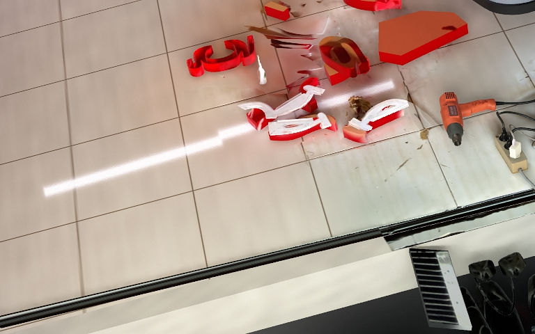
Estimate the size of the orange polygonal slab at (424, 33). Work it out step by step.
True span ≈ 33.6 cm
Opposite edges: (378, 47), (465, 22)
Apparent span = sqrt((465 - 378)^2 + (47 - 22)^2) = 91 px
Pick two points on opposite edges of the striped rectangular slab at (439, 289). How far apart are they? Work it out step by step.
True span ≈ 12.3 cm
Opposite edges: (420, 294), (459, 284)
Apparent span = sqrt((459 - 420)^2 + (294 - 284)^2) = 40 px
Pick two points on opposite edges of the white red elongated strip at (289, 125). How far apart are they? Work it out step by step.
True span ≈ 21.0 cm
Opposite edges: (268, 130), (328, 119)
Apparent span = sqrt((328 - 268)^2 + (130 - 119)^2) = 61 px
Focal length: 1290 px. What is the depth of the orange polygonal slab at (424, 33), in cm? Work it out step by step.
Depth = focal length * true span / apparent span = 1290 * 33.6 / 91 = 476.3 cm
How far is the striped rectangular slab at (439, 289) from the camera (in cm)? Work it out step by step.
Depth = focal length * true span / apparent span = 1290 * 12.3 / 40 = 396.7 cm
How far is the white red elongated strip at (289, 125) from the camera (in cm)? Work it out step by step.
Depth = focal length * true span / apparent span = 1290 * 21.0 / 61 = 444.1 cm
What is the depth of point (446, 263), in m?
3.954
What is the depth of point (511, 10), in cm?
468.2
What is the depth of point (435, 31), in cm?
472.3
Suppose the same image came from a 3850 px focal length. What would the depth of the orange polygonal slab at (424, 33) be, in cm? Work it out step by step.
Depth = focal length * true span / apparent span = 3850 * 33.6 / 91 = 1421.5 cm
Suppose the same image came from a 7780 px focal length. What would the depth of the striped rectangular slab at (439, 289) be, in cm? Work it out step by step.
Depth = focal length * true span / apparent span = 7780 * 12.3 / 40 = 2392.3 cm
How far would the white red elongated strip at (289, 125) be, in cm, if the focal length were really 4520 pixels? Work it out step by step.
Depth = focal length * true span / apparent span = 4520 * 21.0 / 61 = 1556.1 cm
